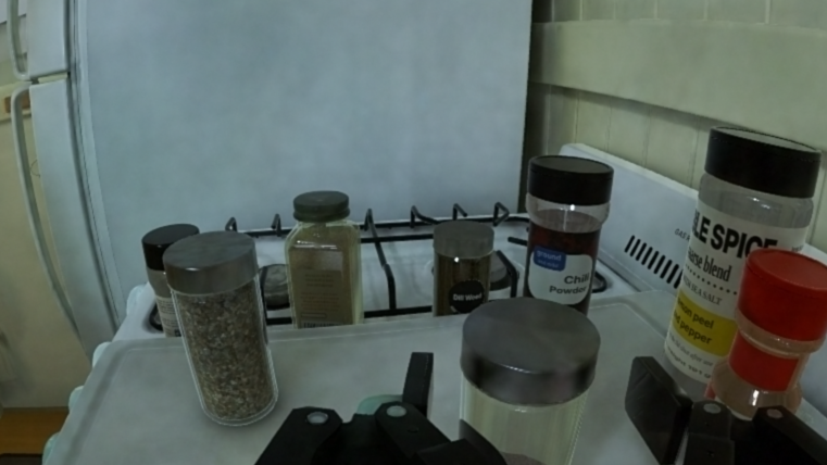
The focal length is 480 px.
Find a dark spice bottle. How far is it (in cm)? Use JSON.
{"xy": [571, 235], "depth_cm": 25.7}
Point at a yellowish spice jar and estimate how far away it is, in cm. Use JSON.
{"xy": [313, 299], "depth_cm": 34.5}
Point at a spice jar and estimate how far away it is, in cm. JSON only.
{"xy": [221, 321], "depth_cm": 19.5}
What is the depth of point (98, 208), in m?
0.556
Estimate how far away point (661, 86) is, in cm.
48.3
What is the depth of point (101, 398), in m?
0.225
